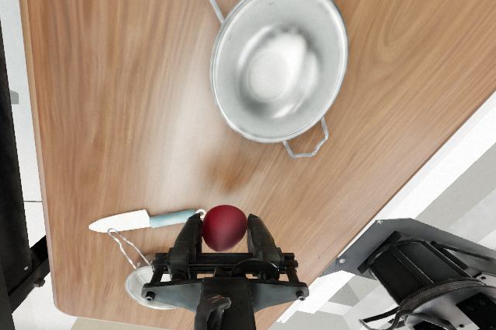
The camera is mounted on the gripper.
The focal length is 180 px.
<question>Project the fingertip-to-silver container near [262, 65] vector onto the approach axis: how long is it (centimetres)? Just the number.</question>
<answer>5</answer>
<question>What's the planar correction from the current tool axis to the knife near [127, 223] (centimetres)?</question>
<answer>left by 12, then down by 4</answer>
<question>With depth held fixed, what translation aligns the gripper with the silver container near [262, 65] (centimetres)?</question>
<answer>right by 3, then up by 13</answer>
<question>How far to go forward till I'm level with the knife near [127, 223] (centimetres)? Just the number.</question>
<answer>5</answer>
